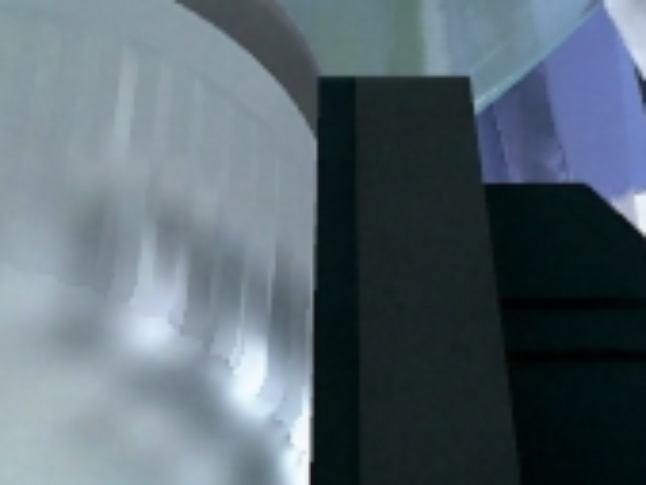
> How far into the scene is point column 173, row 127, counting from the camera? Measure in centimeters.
9.3 cm.
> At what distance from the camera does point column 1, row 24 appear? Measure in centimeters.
9.3 cm.
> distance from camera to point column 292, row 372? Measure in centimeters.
9.3 cm.
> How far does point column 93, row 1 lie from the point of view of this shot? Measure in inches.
3.8 in.
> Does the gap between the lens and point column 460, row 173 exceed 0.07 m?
Yep.
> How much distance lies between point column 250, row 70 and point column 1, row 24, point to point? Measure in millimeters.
12 mm.
